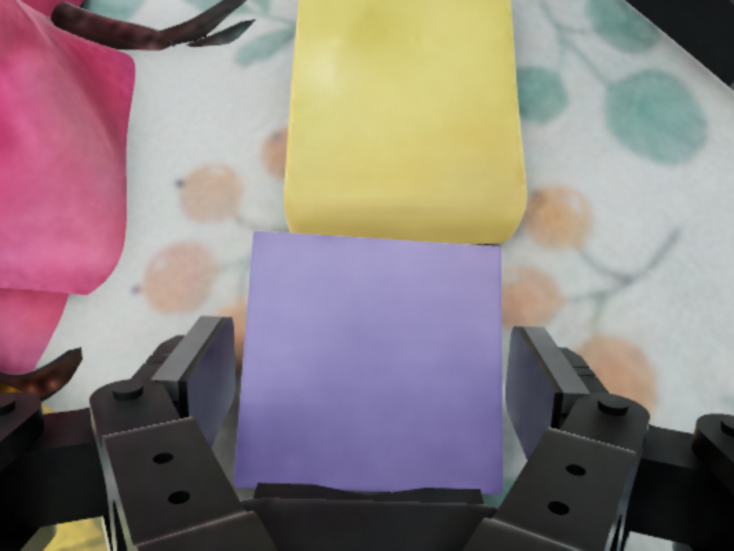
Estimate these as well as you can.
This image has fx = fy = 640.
Guess how far the purple block at (423,367) is from the lens. (in centimetres) Reply in plain English.
About 12.7 centimetres.
Distance from camera: which is greater, pixel (285,356) or pixel (547,266)? Reply in plain English.
Pixel (547,266) is farther.
Tell me the distance between the camera and pixel (251,178). (in centimetres) Reply in plain English.
It's roughly 19.4 centimetres from the lens.
Which would the camera see as farther away: pixel (282,313) or pixel (271,105)? Reply in plain English.
Probably pixel (271,105).
Can you tell how far pixel (508,59) is from the camera in centimetres? Reply in plain English.
17.7 centimetres from the camera.
Has pixel (347,360) got more than 30 centimetres of space between it and the camera? (yes/no)
No.
